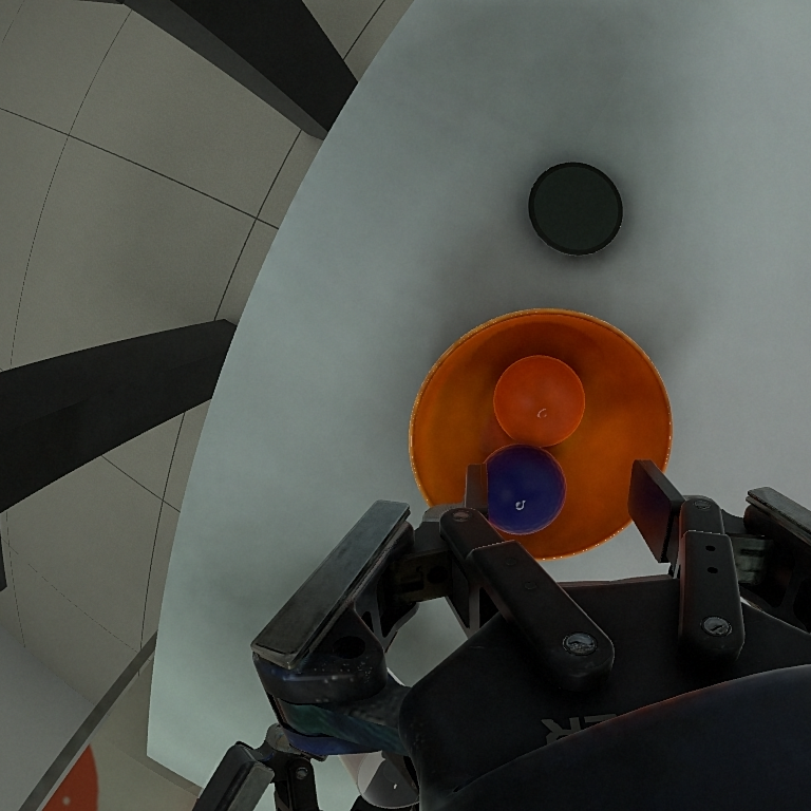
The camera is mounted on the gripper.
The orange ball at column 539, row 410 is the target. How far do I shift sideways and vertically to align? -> 0.4 cm to the left and 1.8 cm up
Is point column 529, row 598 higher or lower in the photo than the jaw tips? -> lower
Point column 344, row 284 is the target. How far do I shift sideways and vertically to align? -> 9.9 cm to the left and 7.1 cm up
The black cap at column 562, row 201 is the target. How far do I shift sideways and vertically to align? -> 1.0 cm to the right and 11.1 cm up
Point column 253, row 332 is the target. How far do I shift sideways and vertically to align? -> 15.4 cm to the left and 4.8 cm up
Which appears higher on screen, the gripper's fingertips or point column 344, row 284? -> point column 344, row 284
